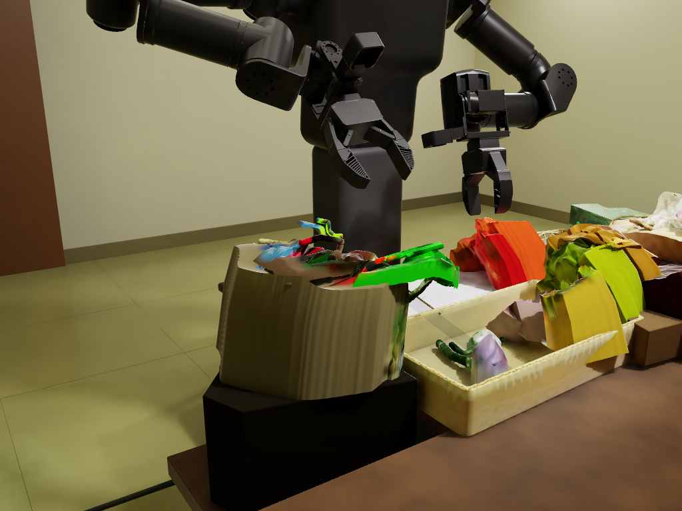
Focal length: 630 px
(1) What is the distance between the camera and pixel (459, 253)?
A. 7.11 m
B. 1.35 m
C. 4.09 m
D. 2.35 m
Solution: B. 1.35 m
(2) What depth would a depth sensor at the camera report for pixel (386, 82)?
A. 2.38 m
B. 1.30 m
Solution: B. 1.30 m
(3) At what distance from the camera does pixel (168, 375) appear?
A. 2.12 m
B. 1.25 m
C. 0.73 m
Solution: A. 2.12 m
